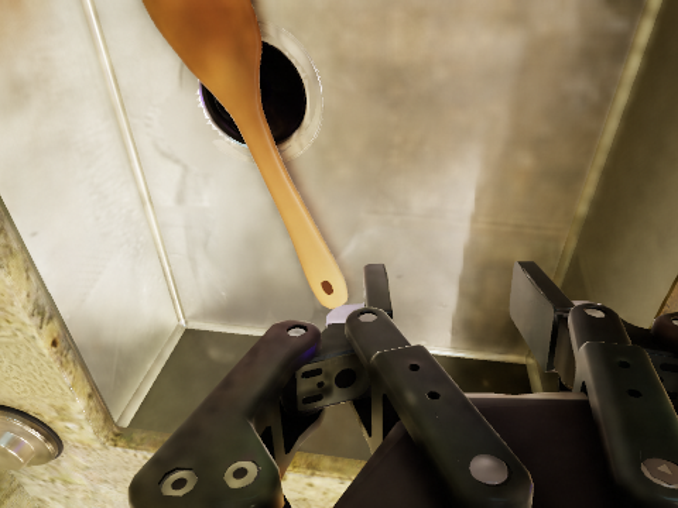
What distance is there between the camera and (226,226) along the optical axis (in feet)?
1.454

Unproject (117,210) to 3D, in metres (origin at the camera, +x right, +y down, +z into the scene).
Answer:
(-0.188, -0.037, 0.395)

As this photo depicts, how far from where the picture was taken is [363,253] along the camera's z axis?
43.5cm

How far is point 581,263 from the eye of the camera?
0.369 m

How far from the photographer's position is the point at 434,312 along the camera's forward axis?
1.516 ft

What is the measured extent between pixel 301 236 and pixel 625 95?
27.3cm

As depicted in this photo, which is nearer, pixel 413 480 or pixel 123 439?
pixel 413 480

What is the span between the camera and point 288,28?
13.10 inches

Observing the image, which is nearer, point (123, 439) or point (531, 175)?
point (531, 175)

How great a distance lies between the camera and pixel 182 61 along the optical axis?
13.84 inches

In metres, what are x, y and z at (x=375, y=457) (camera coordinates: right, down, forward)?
(0.006, 0.036, 0.082)

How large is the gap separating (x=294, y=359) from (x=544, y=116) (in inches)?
12.05

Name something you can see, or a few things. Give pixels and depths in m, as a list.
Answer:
- wooden spatula (230, 68): 0.347 m

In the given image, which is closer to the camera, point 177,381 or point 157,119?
point 157,119

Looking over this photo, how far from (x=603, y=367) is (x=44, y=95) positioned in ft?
1.158

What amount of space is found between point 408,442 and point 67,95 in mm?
351

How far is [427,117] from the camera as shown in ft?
1.153

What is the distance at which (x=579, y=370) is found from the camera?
0.100m
